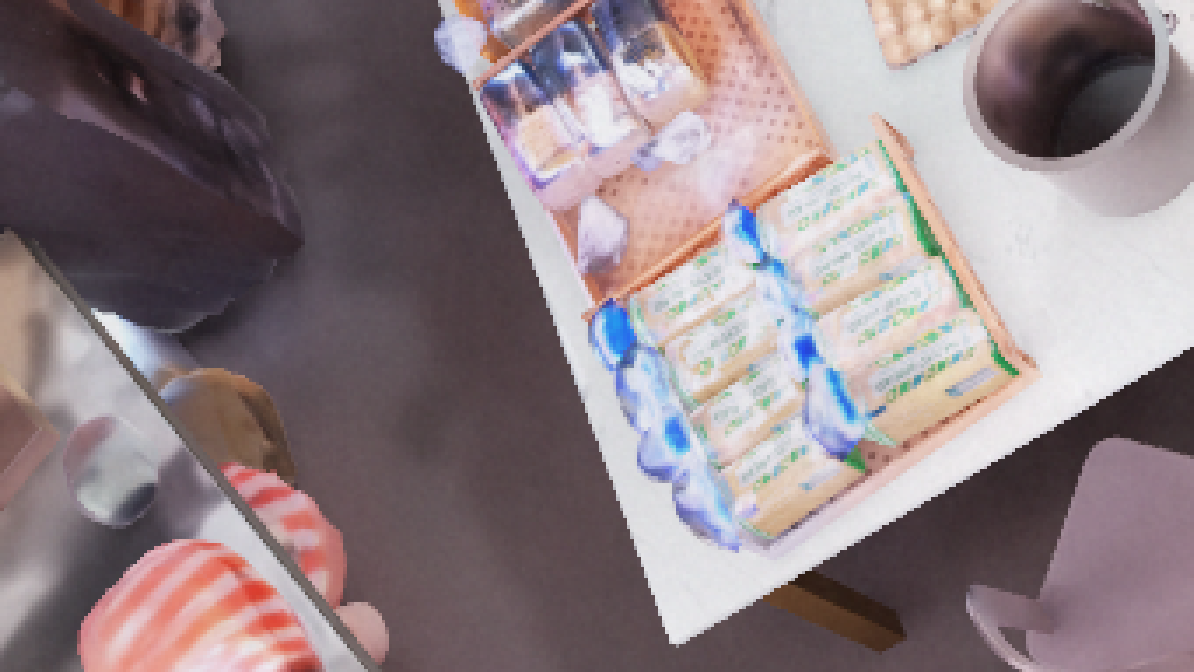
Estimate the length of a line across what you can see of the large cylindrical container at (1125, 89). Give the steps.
True size ≈ 32.3 cm
Opposite edges: (1010, 164), (1179, 22)
Apparent size = √((1179 − 1010)² + (164 − 22)²) = 221 px
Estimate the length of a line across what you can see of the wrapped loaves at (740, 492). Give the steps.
True size ≈ 29.9 cm
Opposite edges: (676, 511), (861, 457)
Apparent size = √((861 − 676)² + (511 − 457)²) = 193 px
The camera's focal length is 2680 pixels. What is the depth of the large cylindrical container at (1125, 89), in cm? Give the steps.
Depth = focal length × true size ÷ apparent size = 2680 × 32.3 ÷ 221 = 391.7 cm
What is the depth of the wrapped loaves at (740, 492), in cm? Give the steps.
Depth = focal length × true size ÷ apparent size = 2680 × 29.9 ÷ 193 = 415.2 cm
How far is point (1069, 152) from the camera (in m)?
4.238
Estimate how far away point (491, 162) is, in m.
5.638
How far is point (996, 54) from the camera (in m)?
4.071
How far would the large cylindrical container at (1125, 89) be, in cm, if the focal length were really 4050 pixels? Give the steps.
Depth = focal length × true size ÷ apparent size = 4050 × 32.3 ÷ 221 = 591.9 cm
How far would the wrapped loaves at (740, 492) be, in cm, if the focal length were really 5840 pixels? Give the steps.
Depth = focal length × true size ÷ apparent size = 5840 × 29.9 ÷ 193 = 904.7 cm
